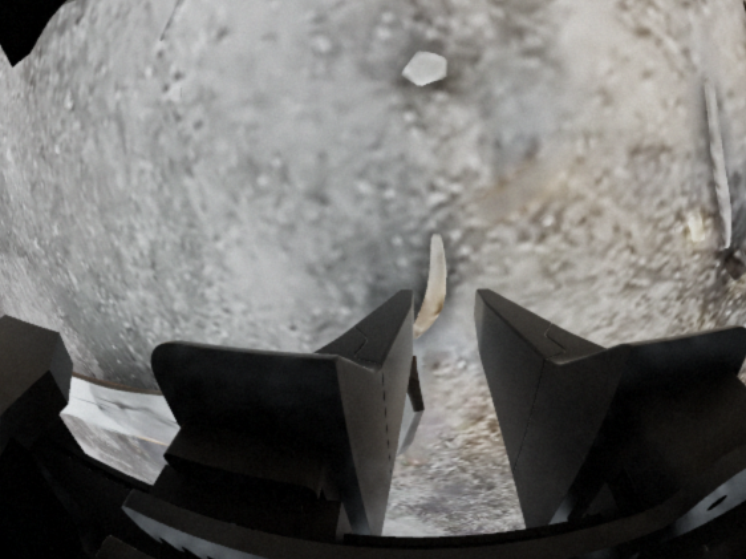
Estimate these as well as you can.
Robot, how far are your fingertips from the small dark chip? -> roughly 150 mm
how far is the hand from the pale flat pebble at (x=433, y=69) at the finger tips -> roughly 76 mm
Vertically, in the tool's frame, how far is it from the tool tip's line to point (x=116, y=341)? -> down 65 mm
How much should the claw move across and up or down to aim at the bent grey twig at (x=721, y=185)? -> right 124 mm, up 44 mm
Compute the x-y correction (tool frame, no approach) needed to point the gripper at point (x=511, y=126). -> right 24 mm, up 57 mm
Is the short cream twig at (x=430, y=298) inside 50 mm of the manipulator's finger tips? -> yes
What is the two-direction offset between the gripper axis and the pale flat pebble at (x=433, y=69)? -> left 4 mm, up 74 mm
